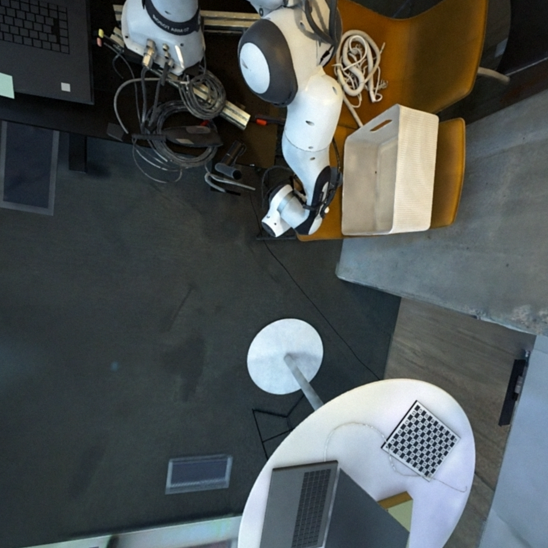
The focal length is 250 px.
Estimate the real-world distance between the white bin at [408, 146] and the thick white rope at [359, 89].
A) 40.9 cm
B) 23.6 cm
A
Estimate the real-world distance between the point at [536, 20] and the laptop at [293, 530].
A) 132.6 cm
B) 418.3 cm
C) 235.5 cm
C
Estimate the real-world distance between the point at [501, 422] and the point at [139, 63].
A) 695.9 cm
B) 382.7 cm
C) 210.4 cm
D) 115.7 cm
C
